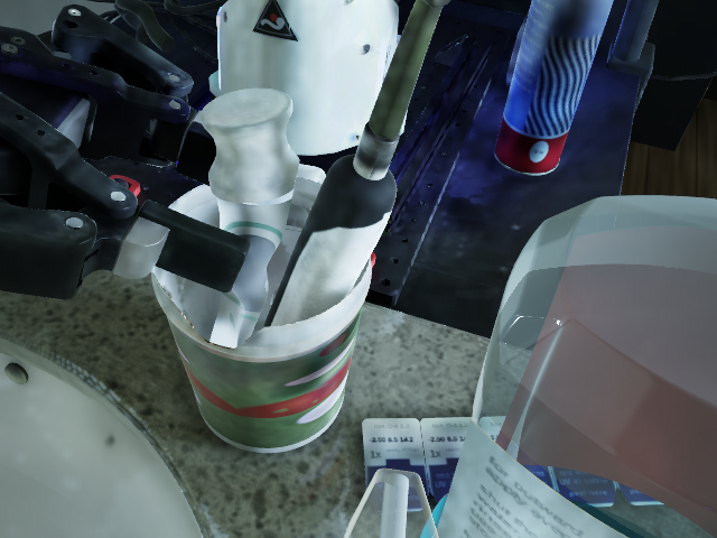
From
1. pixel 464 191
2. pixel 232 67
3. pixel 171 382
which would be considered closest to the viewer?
pixel 171 382

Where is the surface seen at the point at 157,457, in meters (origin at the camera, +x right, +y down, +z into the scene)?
(-0.099, 0.093, 0.343)

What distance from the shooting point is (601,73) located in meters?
0.803

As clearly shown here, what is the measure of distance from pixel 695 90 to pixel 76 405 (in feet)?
5.900

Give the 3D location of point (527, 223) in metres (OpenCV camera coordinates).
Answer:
(0.150, -0.040, 0.621)

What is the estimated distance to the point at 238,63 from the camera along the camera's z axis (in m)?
0.569

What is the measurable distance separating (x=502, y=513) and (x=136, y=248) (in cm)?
13.2

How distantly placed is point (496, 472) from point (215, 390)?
161 millimetres

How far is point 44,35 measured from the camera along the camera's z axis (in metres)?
0.274

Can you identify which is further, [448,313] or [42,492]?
[448,313]

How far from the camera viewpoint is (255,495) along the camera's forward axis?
1.056 feet

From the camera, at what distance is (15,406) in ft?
1.342

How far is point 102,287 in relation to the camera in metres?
0.401

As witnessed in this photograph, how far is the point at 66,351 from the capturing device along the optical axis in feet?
1.214

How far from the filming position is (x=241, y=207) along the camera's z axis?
9.55 inches

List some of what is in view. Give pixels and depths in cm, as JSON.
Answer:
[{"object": "spray can", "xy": [543, 100], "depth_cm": 60.7}]

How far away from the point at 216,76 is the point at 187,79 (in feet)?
1.264

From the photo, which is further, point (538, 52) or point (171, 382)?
point (538, 52)
